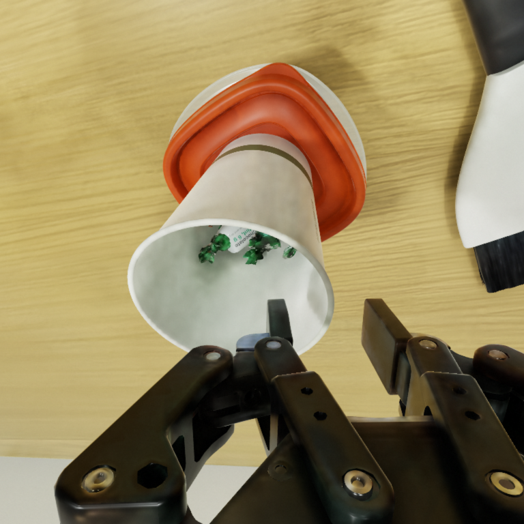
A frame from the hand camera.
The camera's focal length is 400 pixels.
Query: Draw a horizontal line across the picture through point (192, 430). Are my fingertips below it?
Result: no
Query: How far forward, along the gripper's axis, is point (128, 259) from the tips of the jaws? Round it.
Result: 25 centimeters
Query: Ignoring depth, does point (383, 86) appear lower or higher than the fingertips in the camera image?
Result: higher
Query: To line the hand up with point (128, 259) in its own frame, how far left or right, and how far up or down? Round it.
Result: left by 16 centimeters; down by 5 centimeters
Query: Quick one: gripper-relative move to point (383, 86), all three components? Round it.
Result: right by 6 centimeters; up by 11 centimeters; forward by 15 centimeters
